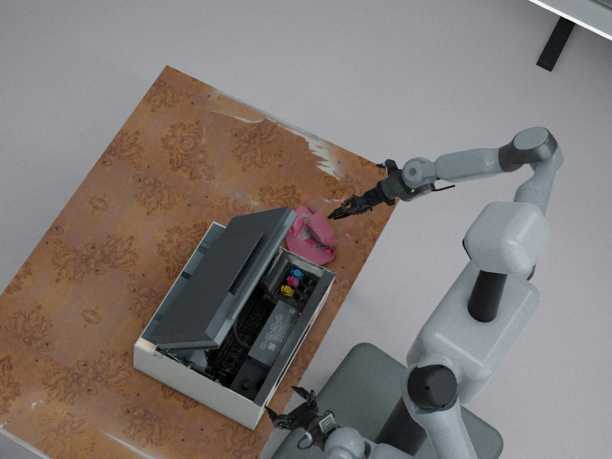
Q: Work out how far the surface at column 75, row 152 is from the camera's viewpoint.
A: approx. 4.50 m
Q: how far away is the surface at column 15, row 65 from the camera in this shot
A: approx. 4.64 m
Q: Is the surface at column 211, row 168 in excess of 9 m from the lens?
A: nope
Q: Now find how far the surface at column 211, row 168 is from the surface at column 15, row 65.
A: approx. 1.33 m
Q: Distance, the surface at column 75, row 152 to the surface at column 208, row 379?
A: approx. 1.60 m
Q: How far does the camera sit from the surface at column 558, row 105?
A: approx. 4.91 m
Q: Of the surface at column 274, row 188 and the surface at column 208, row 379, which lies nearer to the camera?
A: the surface at column 208, row 379
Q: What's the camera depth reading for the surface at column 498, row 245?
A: approx. 2.59 m
